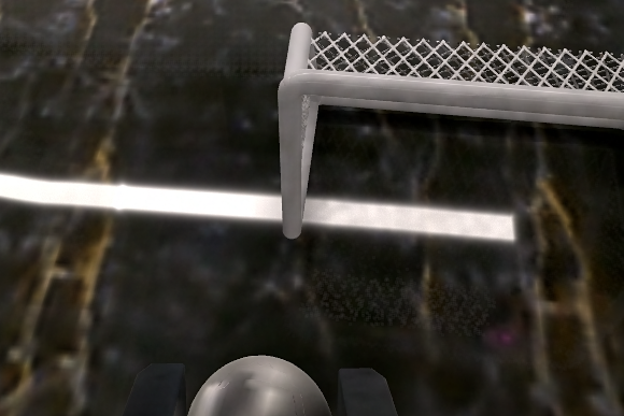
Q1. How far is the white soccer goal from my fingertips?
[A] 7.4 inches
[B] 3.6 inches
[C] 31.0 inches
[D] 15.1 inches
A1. B

